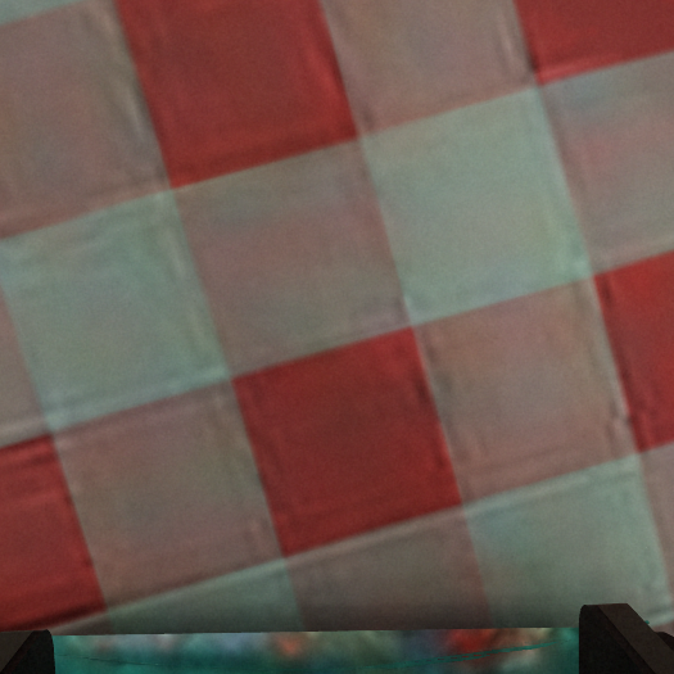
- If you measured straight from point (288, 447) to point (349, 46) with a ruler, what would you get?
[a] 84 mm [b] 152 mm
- a
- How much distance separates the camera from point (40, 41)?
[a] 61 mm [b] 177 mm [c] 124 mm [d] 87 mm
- b
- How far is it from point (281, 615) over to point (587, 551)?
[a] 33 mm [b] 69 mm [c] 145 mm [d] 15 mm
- b
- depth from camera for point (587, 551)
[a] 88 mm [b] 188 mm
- b
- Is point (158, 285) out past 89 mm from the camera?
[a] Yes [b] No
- a
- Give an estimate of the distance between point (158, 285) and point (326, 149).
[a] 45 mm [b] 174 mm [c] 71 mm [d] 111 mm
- a
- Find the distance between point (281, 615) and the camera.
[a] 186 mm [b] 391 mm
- a
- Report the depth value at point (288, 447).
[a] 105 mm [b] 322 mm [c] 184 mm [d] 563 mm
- c
